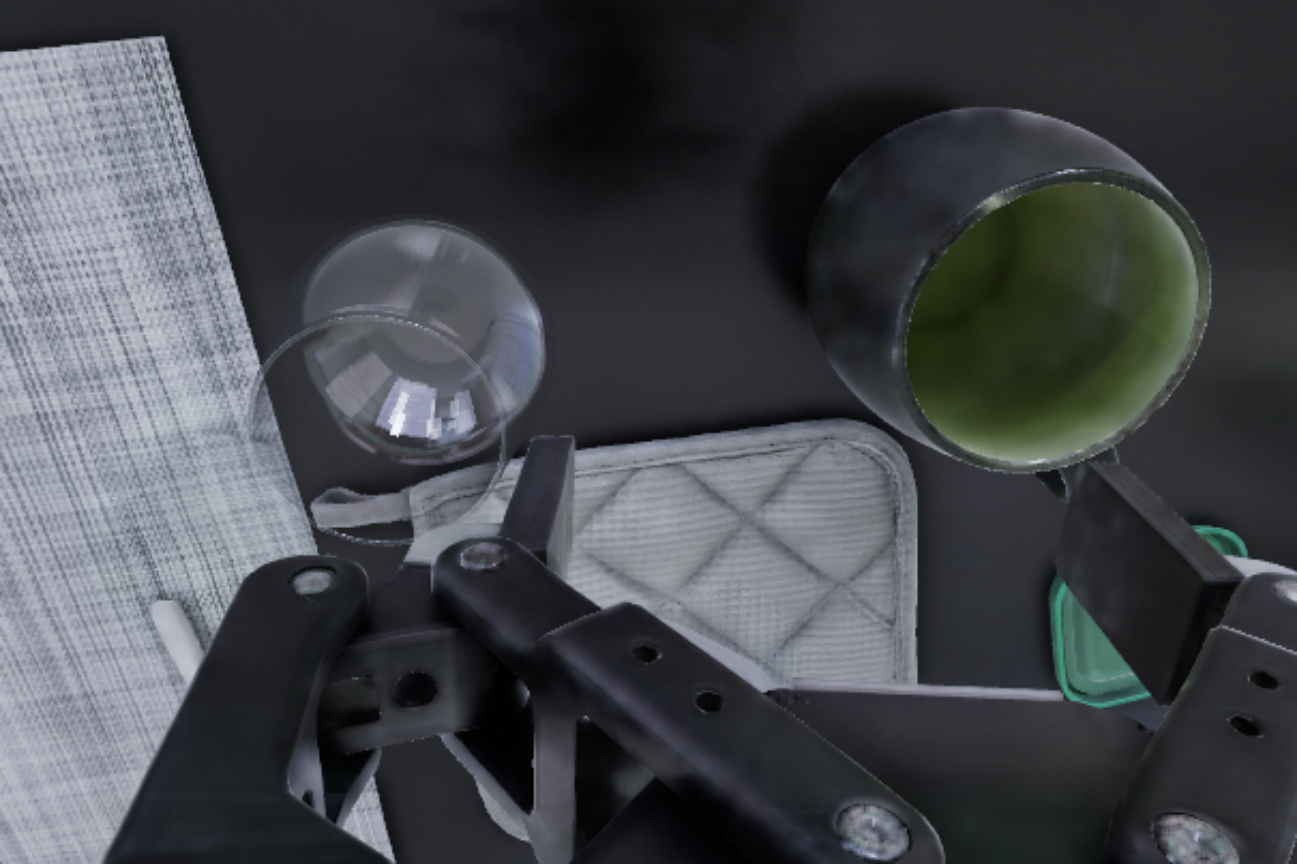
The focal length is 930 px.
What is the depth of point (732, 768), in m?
0.076
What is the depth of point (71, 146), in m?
0.309
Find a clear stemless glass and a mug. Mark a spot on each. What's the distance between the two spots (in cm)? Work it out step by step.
Clear stemless glass: pixel (401, 350), depth ≈ 34.6 cm
Mug: pixel (1038, 341), depth ≈ 33.4 cm
Gap across the image ≈ 23.2 cm
Depth gap = 34.6 − 33.4 = 1.2 cm
Straight-line distance = √(gap across the image² + depth gap²) = √(23.2² + 1.2²) = 23.2 cm
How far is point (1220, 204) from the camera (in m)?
0.355
